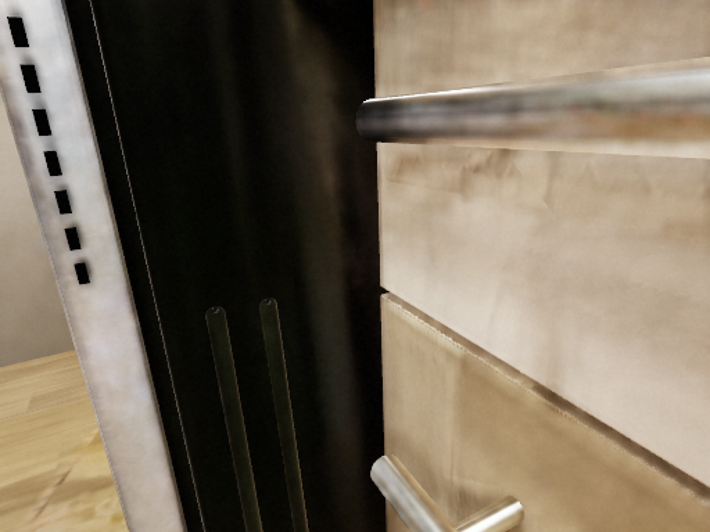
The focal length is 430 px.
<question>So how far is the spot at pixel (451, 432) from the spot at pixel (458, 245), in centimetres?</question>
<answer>8</answer>
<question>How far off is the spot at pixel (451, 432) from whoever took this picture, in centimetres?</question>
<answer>17</answer>
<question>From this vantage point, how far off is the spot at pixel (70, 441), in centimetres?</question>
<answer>112</answer>
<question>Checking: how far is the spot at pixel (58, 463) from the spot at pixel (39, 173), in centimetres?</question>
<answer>121</answer>
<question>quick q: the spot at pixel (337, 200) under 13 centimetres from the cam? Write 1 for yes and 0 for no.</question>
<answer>0</answer>
